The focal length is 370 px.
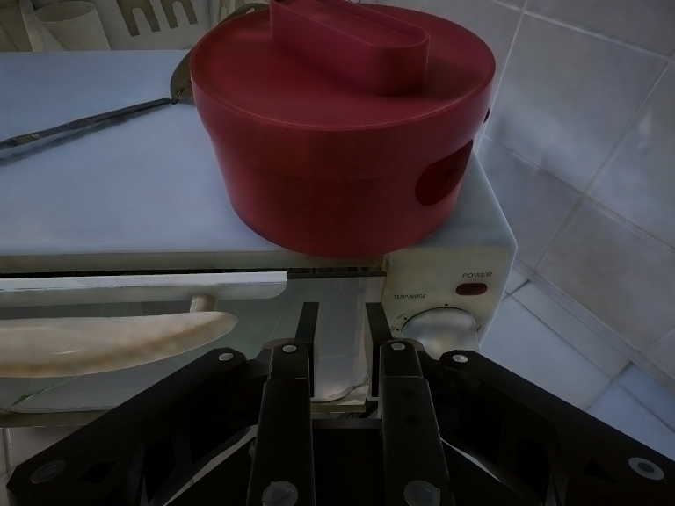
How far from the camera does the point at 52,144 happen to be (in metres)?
0.21

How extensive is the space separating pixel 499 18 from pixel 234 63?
27.1 cm

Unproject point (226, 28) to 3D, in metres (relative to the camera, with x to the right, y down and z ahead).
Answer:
(-0.049, -0.099, 0.164)

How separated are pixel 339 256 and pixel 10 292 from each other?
13.5 cm

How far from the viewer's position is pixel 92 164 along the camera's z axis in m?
0.20

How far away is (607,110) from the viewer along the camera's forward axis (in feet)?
0.90

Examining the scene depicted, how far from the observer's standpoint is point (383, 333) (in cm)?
13.5

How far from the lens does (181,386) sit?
3.90 inches

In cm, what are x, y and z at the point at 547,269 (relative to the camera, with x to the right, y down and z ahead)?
(21.6, 1.7, 38.4)

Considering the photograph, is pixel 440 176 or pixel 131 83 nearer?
pixel 440 176

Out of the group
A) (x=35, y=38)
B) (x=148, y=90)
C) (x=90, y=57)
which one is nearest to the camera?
(x=148, y=90)

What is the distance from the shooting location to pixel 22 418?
27.3 cm

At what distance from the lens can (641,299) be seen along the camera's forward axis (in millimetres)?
316

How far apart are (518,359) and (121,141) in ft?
1.16

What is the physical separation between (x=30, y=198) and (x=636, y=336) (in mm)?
455

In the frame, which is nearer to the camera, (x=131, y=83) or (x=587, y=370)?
(x=131, y=83)

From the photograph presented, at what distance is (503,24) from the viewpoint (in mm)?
312
